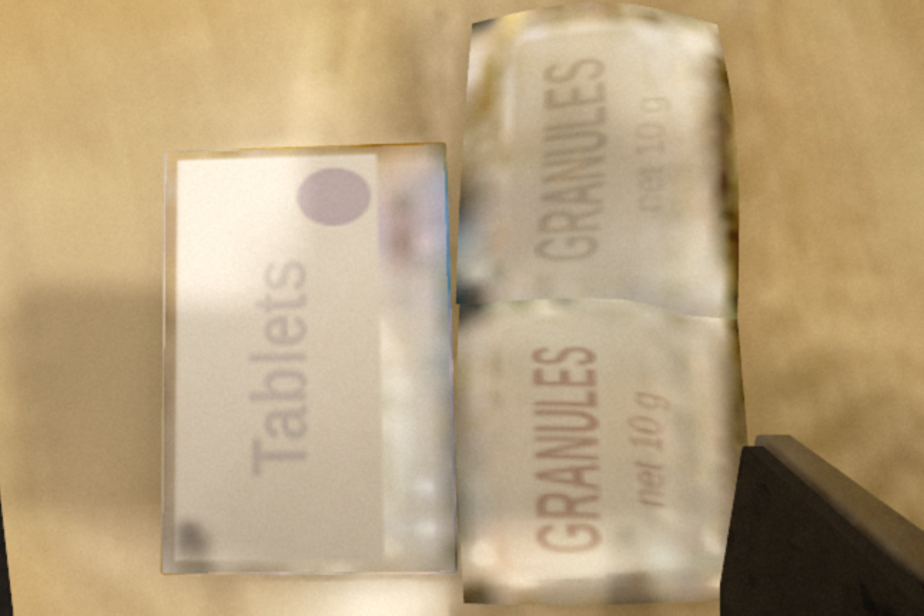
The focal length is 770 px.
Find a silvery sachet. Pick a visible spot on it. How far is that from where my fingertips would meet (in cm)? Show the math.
Where the fingertips would meet: pixel (366, 534), depth ~ 9.3 cm
Silvery sachet: pixel (569, 432), depth ~ 19.0 cm
Forward = object depth - fingertip depth = 19.0 - 9.3 = 9.7 cm
Right of the fingertips ~ 4.9 cm
Down from the fingertips ~ 0.4 cm
Total distance = sqrt(forward**2 + right**2 + down**2) = sqrt(9.7**2 + 4.9**2 + 0.4**2) = 10.9 cm
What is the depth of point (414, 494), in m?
0.168
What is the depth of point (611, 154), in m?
0.198
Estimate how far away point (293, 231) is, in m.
0.176
